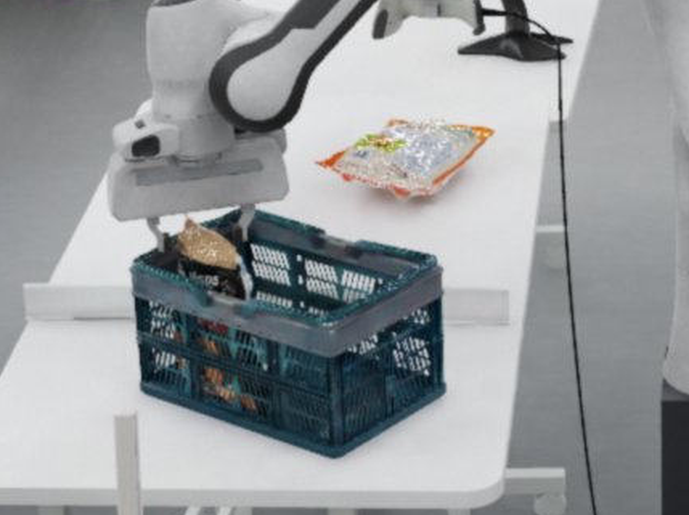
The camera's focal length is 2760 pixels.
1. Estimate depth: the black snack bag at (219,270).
3.04m.
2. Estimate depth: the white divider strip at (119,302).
3.35m.
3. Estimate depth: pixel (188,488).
2.95m.
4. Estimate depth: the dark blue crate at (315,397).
2.98m.
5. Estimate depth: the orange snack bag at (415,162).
3.63m.
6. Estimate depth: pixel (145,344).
3.14m.
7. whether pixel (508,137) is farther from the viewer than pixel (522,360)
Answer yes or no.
No.
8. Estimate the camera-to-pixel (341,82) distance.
4.22m.
